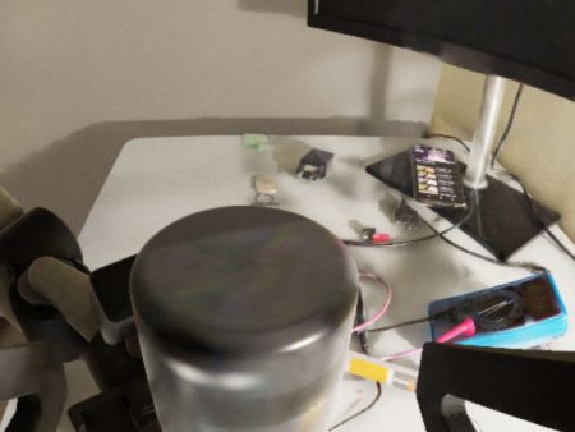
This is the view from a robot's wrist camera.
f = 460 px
**Which one is closer up, the black smartphone @ (447, 191) or pixel (295, 226)? Tell me briefly.**
Pixel (295, 226), it seems.

**Which one is closer up, pixel (376, 18) or pixel (426, 347)? Tell me briefly.**
Pixel (426, 347), it seems.

**Which one is closer up, pixel (189, 324) or pixel (532, 316)? Tell me briefly.**
Pixel (189, 324), it seems.

**Which one is closer up, the black charger @ (311, 170) or pixel (511, 24)? Tell me briefly.**
Pixel (511, 24), it seems.

**I want to know how far pixel (435, 363) is from the camera. In millimetres, please. Tell me briefly.**
Estimated at 92 mm.

